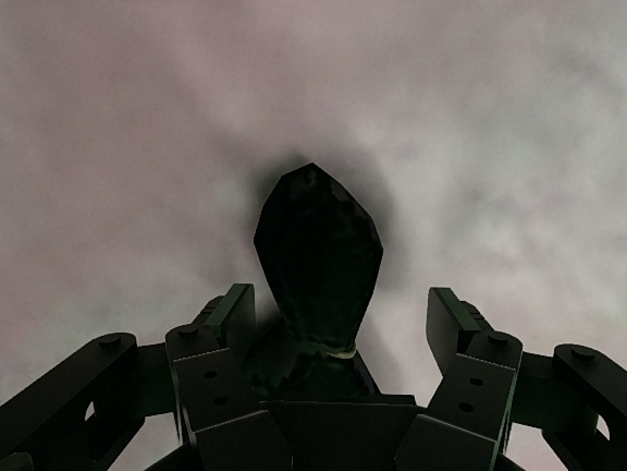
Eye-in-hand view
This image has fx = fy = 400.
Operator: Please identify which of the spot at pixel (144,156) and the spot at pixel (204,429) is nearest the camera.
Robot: the spot at pixel (204,429)
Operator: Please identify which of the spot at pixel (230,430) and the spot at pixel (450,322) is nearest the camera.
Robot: the spot at pixel (230,430)
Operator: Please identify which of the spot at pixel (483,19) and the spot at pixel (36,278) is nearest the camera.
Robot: the spot at pixel (483,19)
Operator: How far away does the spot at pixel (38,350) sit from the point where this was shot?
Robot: approximately 19.0 centimeters
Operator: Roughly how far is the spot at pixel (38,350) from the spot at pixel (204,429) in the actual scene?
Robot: approximately 16.8 centimeters
